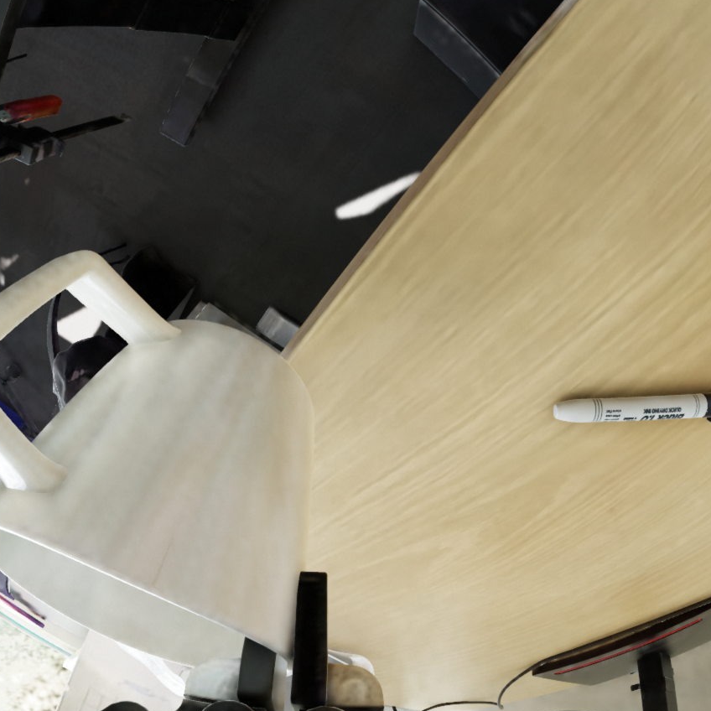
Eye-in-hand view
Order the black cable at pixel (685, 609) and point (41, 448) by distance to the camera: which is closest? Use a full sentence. When the black cable at pixel (685, 609) and point (41, 448) are compared by distance to the camera, the closer is point (41, 448).
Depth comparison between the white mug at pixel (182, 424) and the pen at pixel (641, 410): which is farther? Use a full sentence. Comparing the pen at pixel (641, 410) and the white mug at pixel (182, 424), the more distant object is the pen.
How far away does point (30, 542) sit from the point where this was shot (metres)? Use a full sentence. Seen from the camera, point (30, 542) lies at a depth of 0.103 metres.
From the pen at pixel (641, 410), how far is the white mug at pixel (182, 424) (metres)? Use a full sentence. Going straight from the pen at pixel (641, 410) to the white mug at pixel (182, 424) covers 0.194 metres.
